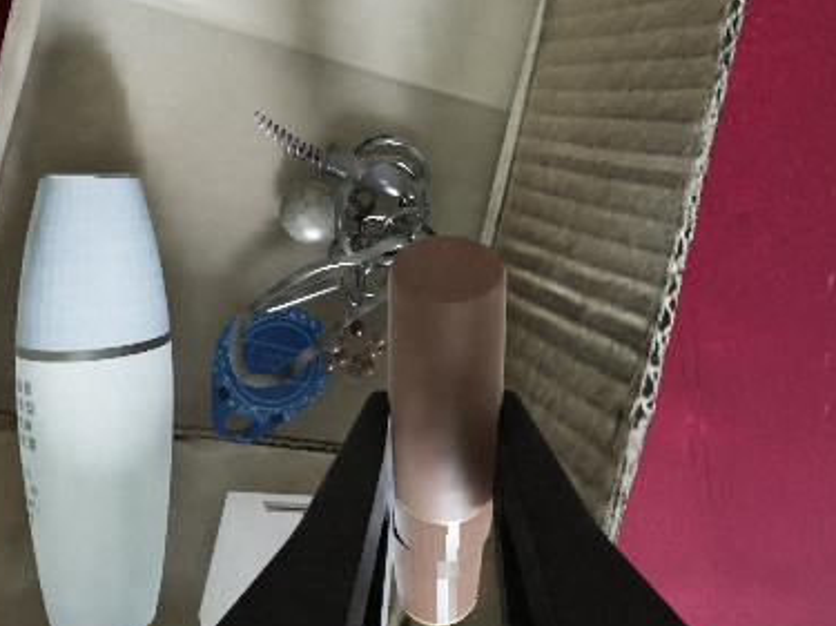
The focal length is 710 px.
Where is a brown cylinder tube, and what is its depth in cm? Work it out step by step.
Location: (442, 486)
Endpoints: (387, 397), (501, 397)
Apparent size = 501 - 387 = 114 px
Real size ≈ 1.6 cm
Distance = focal length * real size / apparent size = 710 * 1.6 / 114 = 10.0 cm
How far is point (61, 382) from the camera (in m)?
0.125
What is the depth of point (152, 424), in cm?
13.4
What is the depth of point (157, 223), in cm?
15.2
